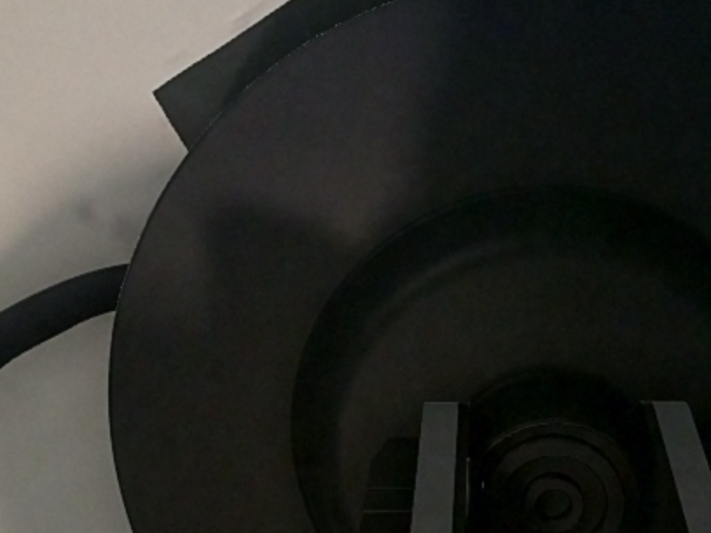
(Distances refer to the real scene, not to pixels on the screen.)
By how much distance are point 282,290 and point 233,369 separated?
1.6 cm

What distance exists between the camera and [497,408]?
0.133m

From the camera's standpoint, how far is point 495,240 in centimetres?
13.4

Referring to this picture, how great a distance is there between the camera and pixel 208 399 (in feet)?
0.505

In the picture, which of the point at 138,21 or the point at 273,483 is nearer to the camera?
the point at 273,483

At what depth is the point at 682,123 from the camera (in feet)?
0.435

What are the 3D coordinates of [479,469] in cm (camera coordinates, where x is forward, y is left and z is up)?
(12.8, -1.8, -2.9)

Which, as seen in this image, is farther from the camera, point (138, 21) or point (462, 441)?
point (138, 21)

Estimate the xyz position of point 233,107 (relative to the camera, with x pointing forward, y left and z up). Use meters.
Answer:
(0.142, 0.018, 0.024)

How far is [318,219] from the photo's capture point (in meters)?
0.144

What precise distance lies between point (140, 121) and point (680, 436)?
119mm

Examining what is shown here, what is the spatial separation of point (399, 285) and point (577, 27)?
4.7cm

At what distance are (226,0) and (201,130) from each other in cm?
2.5

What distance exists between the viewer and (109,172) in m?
0.187

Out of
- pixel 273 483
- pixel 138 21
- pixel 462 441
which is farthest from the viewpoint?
pixel 138 21

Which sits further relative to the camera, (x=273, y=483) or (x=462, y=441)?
(x=273, y=483)

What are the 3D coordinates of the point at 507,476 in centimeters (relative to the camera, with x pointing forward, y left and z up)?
(12.6, -2.2, -3.0)

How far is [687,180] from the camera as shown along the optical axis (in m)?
0.134

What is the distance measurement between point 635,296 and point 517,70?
0.038 meters

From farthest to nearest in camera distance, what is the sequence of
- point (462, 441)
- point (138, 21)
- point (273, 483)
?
point (138, 21), point (273, 483), point (462, 441)

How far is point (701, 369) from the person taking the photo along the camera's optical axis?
0.133m

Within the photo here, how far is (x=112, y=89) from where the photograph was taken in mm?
183

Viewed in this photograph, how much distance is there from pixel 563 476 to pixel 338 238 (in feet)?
0.166
